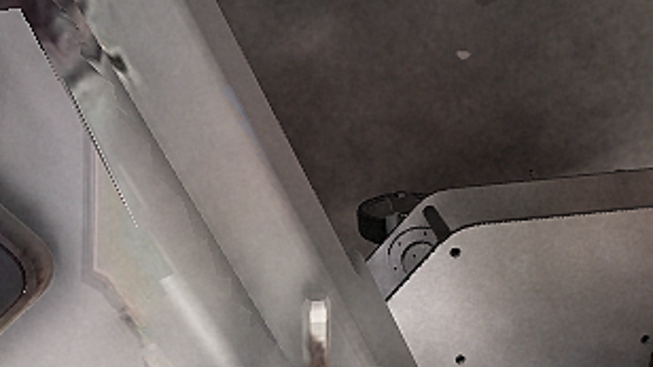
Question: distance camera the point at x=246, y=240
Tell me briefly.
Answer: It's roughly 11.2 cm from the lens.

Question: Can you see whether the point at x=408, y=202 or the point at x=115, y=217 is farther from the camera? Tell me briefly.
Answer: The point at x=408, y=202 is the farther one.

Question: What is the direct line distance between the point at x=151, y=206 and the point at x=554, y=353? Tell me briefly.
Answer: Around 59.6 cm, point to point.

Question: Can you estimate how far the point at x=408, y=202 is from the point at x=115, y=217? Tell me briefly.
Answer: ~72.2 cm

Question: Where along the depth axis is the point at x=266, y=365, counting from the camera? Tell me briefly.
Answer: Depth: 12.2 cm.

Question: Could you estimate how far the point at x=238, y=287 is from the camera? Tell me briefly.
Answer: Close to 12.0 cm.

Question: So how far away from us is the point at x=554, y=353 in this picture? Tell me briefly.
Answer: It's about 57.3 cm away.

